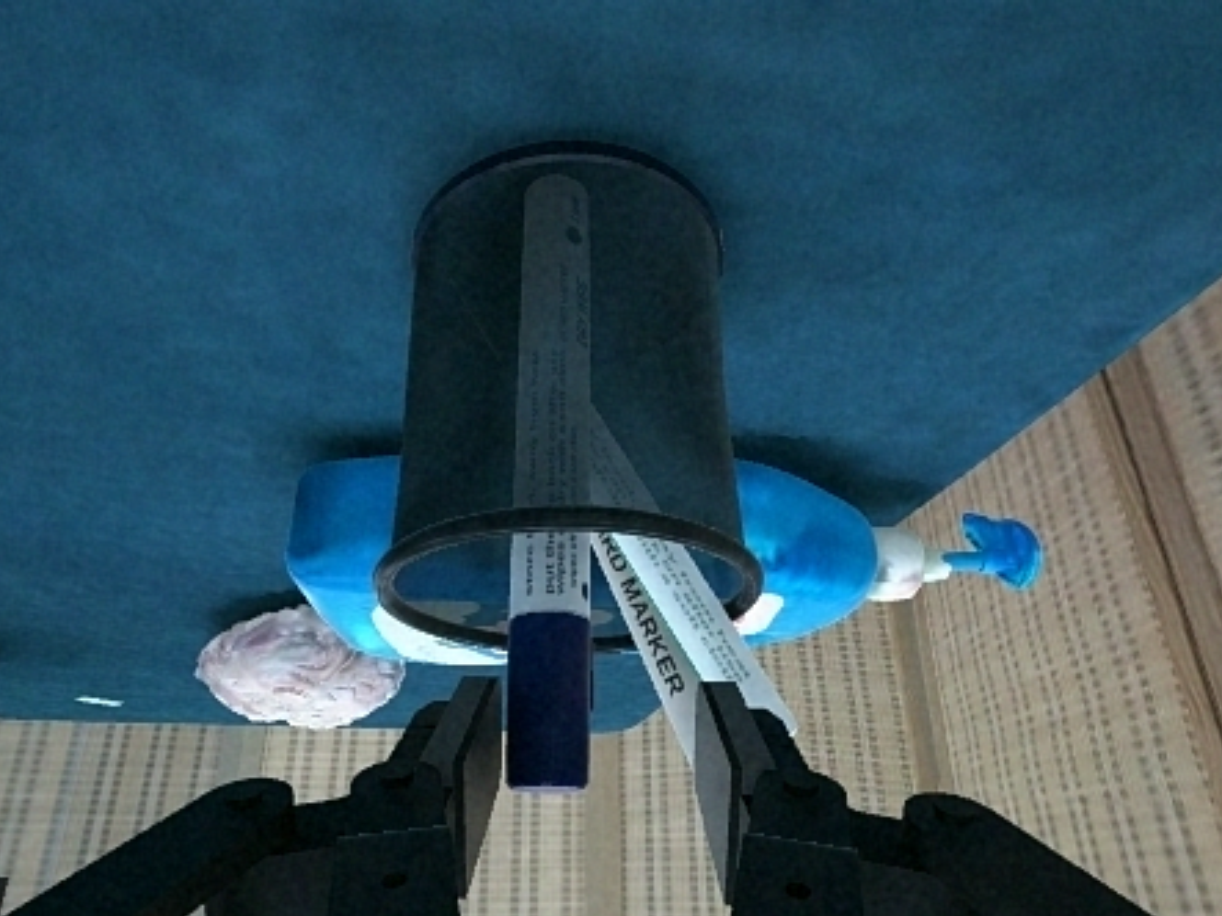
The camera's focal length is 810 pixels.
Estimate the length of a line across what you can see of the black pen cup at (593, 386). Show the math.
Actual size ≈ 7.1 cm
Endpoints: (405, 410), (722, 371)
Apparent size = √((722 - 405)² + (410 - 371)²) = 319 px
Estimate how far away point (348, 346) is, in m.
0.259
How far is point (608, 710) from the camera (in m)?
0.813
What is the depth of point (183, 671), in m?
0.655
